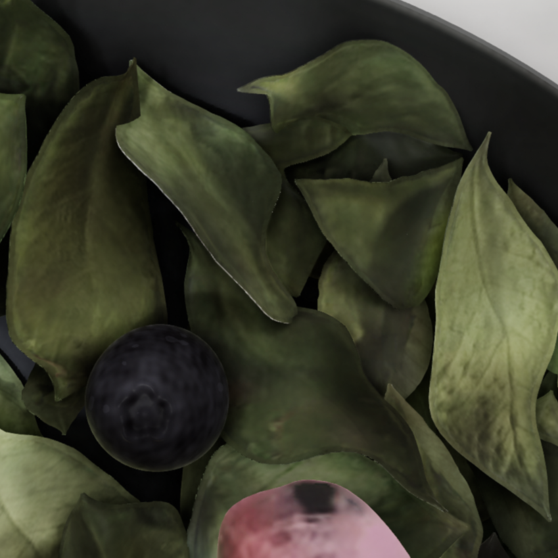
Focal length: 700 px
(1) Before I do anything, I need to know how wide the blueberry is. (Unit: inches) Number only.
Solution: 0.7
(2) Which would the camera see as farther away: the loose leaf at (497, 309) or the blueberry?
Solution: loose leaf
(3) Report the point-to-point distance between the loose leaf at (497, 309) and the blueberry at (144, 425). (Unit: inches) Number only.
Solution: 2.2
